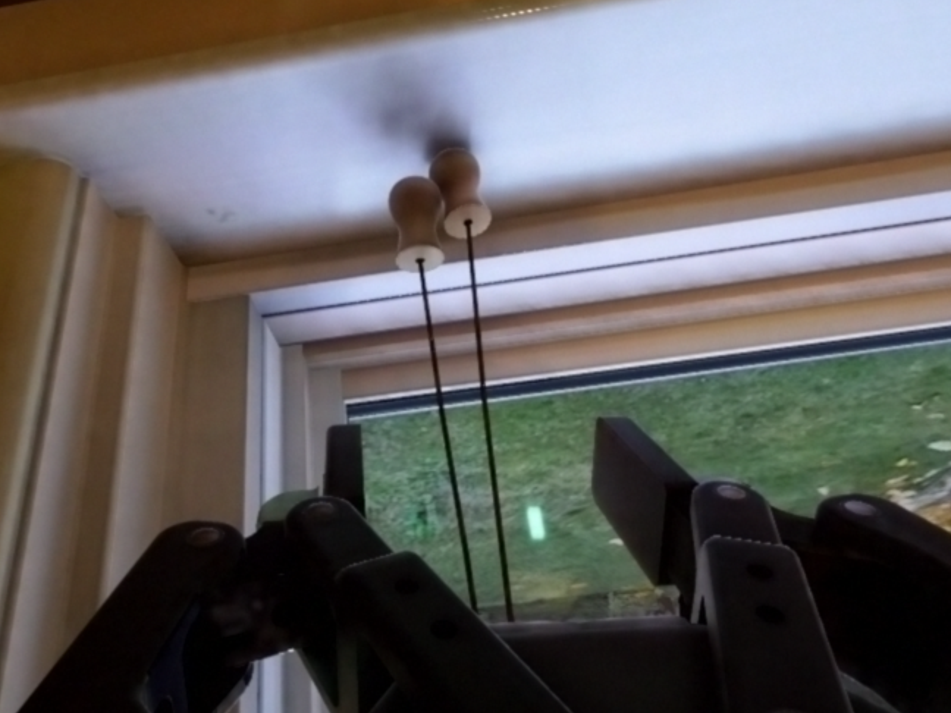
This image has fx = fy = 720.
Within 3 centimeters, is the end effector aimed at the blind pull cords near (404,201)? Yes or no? no
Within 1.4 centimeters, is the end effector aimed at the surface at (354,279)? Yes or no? no
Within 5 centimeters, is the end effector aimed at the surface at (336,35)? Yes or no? no
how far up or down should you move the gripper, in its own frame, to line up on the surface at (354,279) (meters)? Move the gripper 0.016 meters up.
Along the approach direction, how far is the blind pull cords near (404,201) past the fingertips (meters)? Around 0.089 meters to go.
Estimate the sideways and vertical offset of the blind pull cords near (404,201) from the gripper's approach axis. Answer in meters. Go 0.010 meters left and 0.051 meters up.
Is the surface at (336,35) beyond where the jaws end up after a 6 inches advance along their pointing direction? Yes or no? no
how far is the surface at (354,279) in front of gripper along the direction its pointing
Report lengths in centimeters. 13.1 centimeters along the approach axis.
